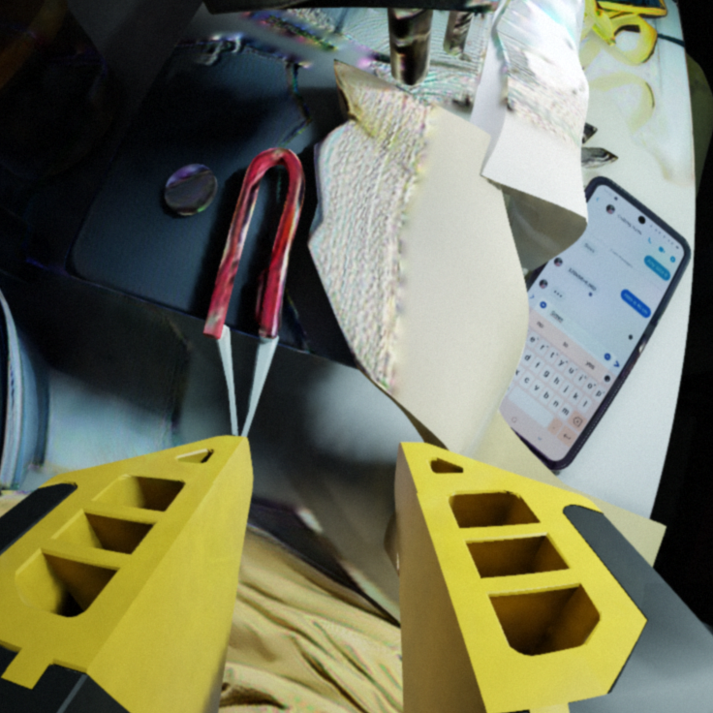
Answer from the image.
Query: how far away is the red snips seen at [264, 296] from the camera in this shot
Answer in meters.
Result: 0.15
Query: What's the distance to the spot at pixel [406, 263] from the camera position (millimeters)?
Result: 154
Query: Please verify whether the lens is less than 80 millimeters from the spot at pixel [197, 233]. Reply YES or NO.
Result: NO
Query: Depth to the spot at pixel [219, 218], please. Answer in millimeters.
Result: 172
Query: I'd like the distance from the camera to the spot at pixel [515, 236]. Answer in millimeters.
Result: 228
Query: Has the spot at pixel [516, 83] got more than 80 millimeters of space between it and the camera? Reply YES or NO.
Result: YES
